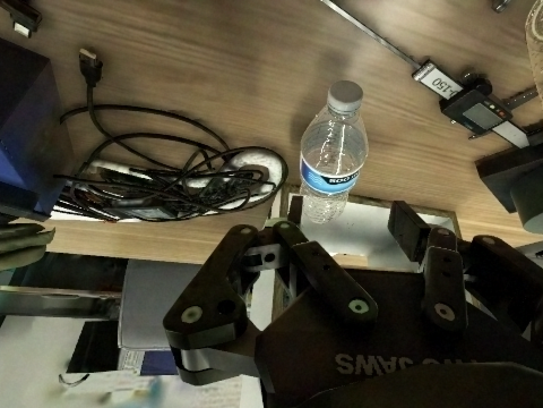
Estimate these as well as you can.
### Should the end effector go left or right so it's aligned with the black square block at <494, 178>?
Right

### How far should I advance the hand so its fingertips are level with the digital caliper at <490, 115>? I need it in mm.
Approx. 84 mm

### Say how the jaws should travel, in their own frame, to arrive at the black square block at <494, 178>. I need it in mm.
196 mm to the right; 23 mm down; 126 mm forward

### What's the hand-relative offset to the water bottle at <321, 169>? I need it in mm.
13 mm to the left; 8 mm up; 60 mm forward

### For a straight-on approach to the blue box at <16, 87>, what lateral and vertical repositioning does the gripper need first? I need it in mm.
241 mm to the left; 74 mm up

